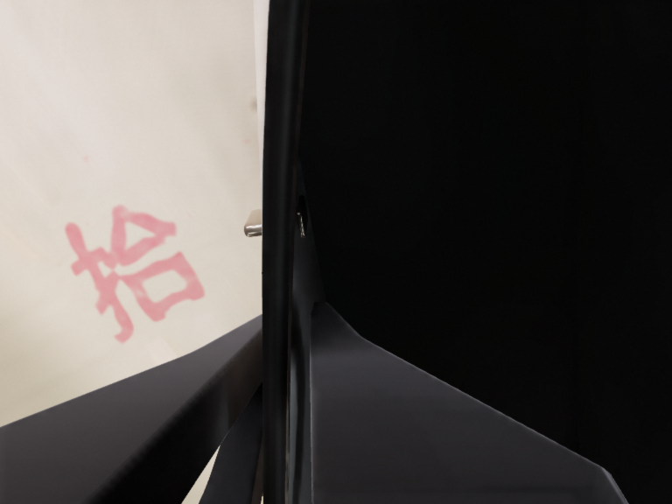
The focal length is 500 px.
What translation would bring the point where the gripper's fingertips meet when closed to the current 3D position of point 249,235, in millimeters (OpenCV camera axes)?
(-15, -22, 29)

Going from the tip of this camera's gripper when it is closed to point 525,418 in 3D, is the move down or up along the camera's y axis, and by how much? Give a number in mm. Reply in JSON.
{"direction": "down", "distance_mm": 56}

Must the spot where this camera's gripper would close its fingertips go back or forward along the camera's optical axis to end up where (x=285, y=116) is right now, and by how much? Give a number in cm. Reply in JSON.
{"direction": "back", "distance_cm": 6.1}

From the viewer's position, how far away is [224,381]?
2.50 inches

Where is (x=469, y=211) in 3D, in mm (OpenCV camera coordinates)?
(49, -15, 182)

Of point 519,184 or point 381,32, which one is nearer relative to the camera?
point 381,32

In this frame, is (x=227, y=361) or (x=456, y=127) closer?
(x=227, y=361)

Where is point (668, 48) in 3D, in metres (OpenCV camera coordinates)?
(0.076, -0.047, 0.114)

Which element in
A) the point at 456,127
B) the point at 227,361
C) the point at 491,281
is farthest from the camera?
the point at 491,281

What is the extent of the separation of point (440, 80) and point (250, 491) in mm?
135

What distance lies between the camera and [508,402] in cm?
21.7

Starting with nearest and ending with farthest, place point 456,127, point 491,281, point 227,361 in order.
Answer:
point 227,361 < point 456,127 < point 491,281

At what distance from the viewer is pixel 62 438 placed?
0.042m

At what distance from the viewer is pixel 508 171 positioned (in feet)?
0.577

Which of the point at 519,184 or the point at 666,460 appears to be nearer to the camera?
the point at 666,460

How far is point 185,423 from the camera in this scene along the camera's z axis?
5.0 cm

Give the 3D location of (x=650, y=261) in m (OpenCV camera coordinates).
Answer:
(0.082, 0.002, 0.130)

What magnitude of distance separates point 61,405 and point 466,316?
171mm

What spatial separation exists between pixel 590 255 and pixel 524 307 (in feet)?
0.115

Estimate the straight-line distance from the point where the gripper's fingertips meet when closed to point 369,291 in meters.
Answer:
0.093

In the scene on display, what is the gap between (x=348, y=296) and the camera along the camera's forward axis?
0.652 feet

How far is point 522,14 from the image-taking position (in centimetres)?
15.6

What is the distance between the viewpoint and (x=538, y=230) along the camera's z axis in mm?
185

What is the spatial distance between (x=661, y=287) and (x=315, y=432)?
121 millimetres

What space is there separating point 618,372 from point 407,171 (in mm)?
93

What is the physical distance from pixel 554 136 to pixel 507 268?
0.051 m

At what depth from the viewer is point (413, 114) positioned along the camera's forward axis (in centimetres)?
16.8
